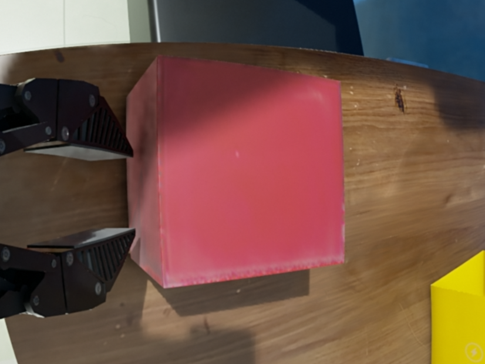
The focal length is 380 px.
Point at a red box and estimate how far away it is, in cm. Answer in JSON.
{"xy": [206, 186], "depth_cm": 17.9}
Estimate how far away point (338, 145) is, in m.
0.214
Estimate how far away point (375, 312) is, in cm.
36.2
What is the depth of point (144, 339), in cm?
25.9
